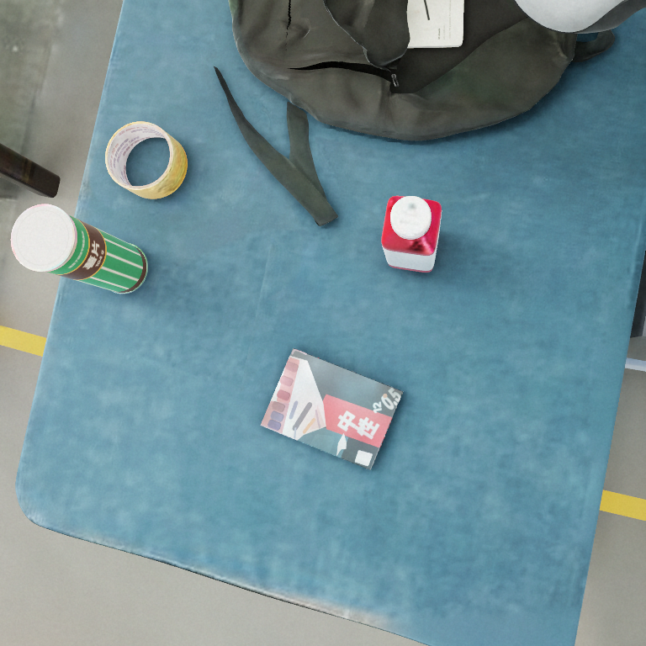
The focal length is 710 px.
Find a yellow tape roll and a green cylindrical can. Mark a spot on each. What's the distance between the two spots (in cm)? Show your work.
Yellow tape roll: pixel (130, 133), depth ≈ 89.6 cm
Green cylindrical can: pixel (123, 258), depth ≈ 83.8 cm
Gap in the image plane ≈ 16.4 cm
Depth gap = 89.6 - 83.8 = 5.8 cm
Total distance = √(gap in the image plane² + depth gap²) = √(16.4² + 5.8²) = 17.4 cm
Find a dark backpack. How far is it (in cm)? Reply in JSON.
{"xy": [330, 56], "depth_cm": 83.9}
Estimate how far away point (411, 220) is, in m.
0.686
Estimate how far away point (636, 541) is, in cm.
154.1
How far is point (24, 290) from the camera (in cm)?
177.1
